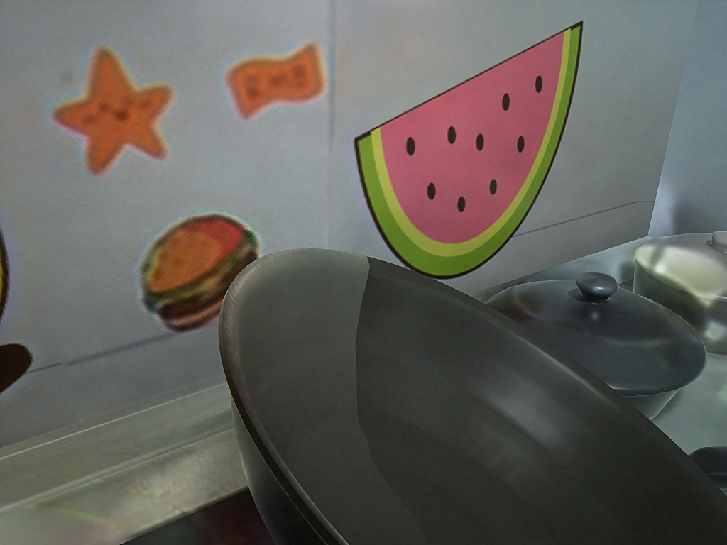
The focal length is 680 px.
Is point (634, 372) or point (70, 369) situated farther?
point (634, 372)

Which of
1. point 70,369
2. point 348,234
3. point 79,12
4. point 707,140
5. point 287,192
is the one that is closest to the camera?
point 79,12

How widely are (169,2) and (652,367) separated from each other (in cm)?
49.4

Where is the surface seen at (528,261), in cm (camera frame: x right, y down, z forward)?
(19.8, -1.3, 82.0)

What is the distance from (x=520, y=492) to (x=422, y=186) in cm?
31.6

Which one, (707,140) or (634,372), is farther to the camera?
(707,140)

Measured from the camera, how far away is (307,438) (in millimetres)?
413

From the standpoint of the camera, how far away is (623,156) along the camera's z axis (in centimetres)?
85.2

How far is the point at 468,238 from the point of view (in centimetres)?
74.3

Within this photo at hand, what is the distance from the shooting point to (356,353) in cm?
47.6

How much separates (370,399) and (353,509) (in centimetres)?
9.4

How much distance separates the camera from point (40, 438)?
21.13 inches

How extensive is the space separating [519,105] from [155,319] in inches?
16.70

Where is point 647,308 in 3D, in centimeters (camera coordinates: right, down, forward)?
(28.0, 3.5, 67.4)

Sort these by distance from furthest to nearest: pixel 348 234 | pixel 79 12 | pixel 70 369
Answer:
pixel 348 234, pixel 70 369, pixel 79 12

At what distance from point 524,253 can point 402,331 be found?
0.353 m

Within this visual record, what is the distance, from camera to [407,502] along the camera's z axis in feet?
1.406

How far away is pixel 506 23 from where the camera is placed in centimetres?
66.1

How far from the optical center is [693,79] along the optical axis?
2.790 ft

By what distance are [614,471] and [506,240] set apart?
35.2 centimetres

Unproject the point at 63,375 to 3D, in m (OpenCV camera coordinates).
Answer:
(-0.235, 0.081, 0.533)

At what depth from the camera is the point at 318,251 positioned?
447 mm

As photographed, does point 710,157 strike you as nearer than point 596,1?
No
